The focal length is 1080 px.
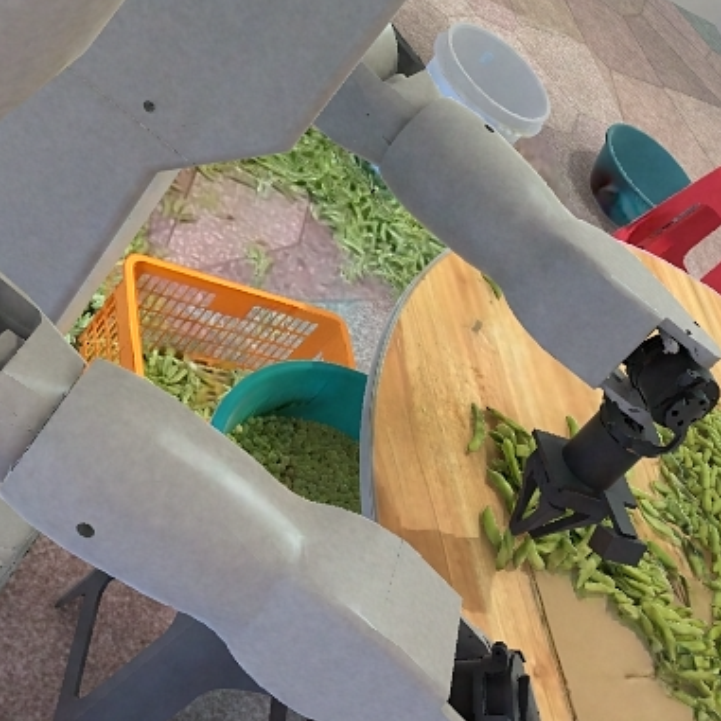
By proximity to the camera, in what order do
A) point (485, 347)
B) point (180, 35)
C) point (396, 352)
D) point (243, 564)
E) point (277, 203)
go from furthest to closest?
point (277, 203)
point (485, 347)
point (396, 352)
point (180, 35)
point (243, 564)

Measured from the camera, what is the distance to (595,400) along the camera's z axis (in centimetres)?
132.2

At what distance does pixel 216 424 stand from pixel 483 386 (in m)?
0.308

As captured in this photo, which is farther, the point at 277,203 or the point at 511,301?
the point at 277,203

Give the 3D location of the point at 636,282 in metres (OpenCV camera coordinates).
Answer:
(0.233, -0.065, 0.909)

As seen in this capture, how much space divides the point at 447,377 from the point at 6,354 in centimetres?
65.4

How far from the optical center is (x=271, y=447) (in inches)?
47.69

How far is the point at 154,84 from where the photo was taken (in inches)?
26.66

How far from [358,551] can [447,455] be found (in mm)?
476

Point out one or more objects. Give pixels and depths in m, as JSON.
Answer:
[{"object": "teal basin", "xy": [292, 385], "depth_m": 1.216}, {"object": "orange plastic basket", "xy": [335, 349], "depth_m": 1.984}]

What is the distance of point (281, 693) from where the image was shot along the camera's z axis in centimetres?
63.5

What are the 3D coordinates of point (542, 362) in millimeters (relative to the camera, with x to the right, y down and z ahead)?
(220, 3, 1301)

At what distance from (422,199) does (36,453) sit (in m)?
0.475

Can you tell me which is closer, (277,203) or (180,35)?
(180,35)

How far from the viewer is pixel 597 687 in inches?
40.47

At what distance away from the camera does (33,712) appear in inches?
58.00

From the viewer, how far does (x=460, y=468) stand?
1.104 metres

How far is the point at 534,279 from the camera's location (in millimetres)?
920
